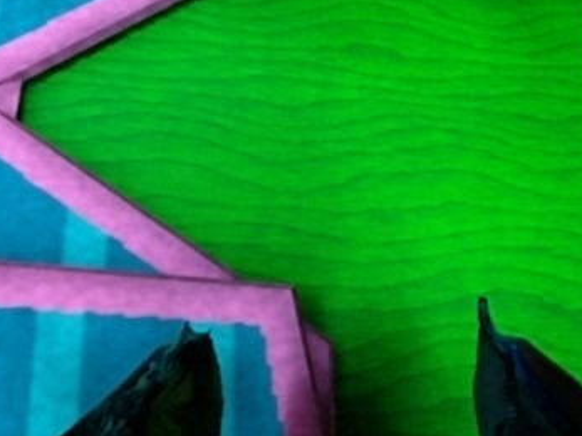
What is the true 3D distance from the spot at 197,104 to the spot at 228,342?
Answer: 52 mm
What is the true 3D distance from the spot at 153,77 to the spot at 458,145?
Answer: 71 mm
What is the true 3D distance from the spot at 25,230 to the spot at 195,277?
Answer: 33 mm
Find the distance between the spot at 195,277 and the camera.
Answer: 113 mm
